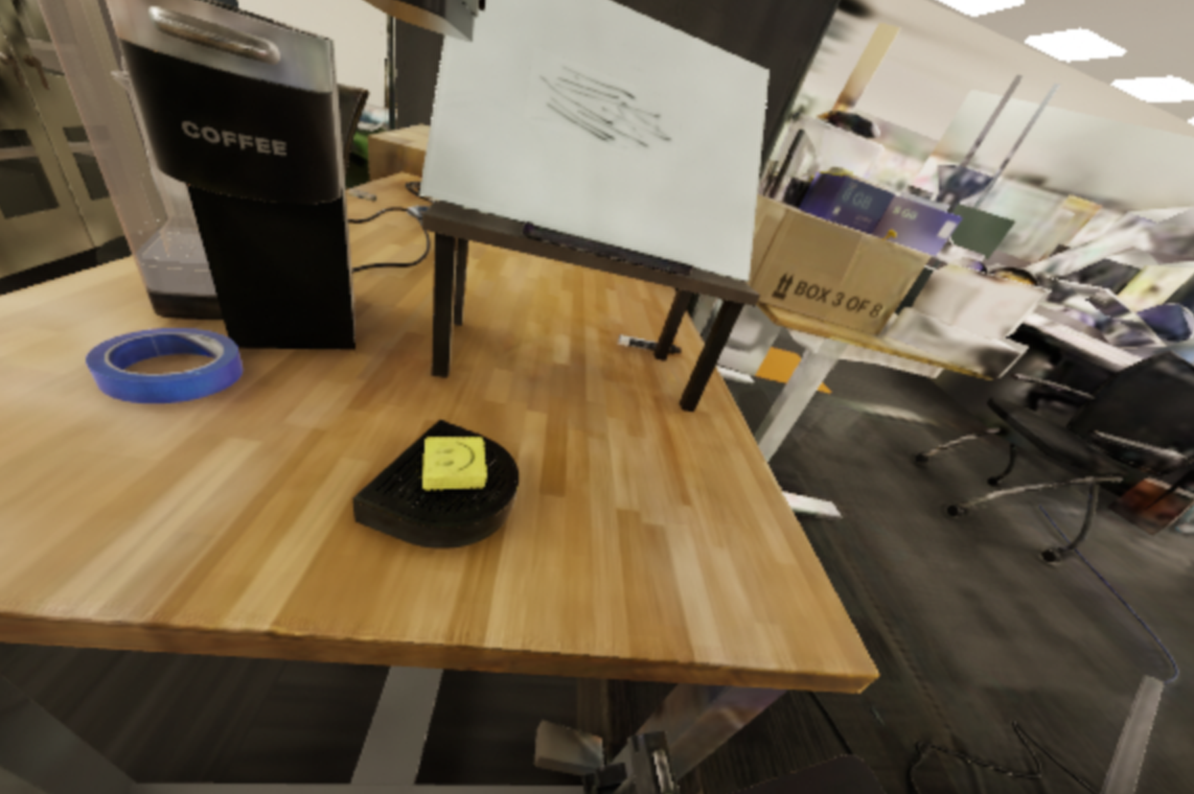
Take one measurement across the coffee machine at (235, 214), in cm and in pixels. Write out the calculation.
Physical size ≈ 32.3 cm
Opposite edges: (218, 2), (246, 348)
Apparent size = sqrt((246 - 218)^2 + (348 - 2)^2) = 347 px
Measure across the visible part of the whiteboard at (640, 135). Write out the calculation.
Physical size ≈ 39.4 cm
Opposite edges: (437, 85), (758, 165)
Apparent size = sqrt((758 - 437)^2 + (165 - 85)^2) = 331 px
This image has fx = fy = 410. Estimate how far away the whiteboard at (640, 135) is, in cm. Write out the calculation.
Distance = focal length * physical size / apparent size = 410 * 39.4 / 331 = 48.8 cm
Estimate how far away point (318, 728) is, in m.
0.781
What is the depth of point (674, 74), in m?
0.514
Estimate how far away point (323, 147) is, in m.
0.336
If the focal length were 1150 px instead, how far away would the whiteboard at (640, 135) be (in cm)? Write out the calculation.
Distance = focal length * physical size / apparent size = 1150 * 39.4 / 331 = 136.9 cm
